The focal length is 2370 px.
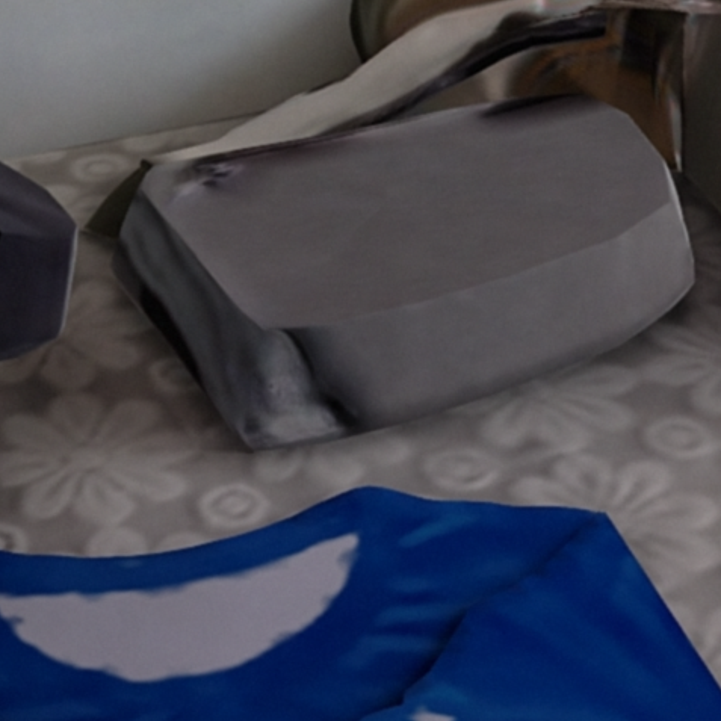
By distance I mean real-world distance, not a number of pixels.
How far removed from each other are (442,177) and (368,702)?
0.979 ft

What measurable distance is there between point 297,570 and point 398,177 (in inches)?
8.86

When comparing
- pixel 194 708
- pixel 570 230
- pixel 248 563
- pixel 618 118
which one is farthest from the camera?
pixel 618 118

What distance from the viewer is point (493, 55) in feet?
3.919

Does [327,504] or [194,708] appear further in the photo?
[327,504]

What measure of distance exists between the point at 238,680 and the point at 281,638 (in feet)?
0.096

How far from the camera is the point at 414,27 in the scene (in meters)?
1.220

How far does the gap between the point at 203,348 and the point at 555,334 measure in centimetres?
15.9

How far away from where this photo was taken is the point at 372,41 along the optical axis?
1.240 metres

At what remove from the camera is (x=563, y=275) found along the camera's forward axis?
1.056 m

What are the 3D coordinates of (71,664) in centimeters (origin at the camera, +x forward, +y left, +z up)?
(91.3, 11.0, -11.6)

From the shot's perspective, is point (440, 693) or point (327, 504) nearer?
point (440, 693)

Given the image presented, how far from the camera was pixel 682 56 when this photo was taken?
1203 mm

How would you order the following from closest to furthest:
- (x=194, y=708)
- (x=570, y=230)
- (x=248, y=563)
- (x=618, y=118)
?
(x=194, y=708) < (x=248, y=563) < (x=570, y=230) < (x=618, y=118)

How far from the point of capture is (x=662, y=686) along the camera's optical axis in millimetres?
909

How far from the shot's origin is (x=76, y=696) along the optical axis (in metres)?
0.899

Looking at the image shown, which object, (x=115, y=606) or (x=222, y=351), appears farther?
(x=222, y=351)

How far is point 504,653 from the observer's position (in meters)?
0.918

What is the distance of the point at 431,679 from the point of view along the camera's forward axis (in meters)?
0.903

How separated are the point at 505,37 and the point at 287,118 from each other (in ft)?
0.387

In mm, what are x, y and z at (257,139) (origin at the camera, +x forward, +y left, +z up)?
(1191, 52, 111)

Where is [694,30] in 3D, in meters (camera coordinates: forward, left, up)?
(1.190, -0.169, 0.167)

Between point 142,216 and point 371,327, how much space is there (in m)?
0.136
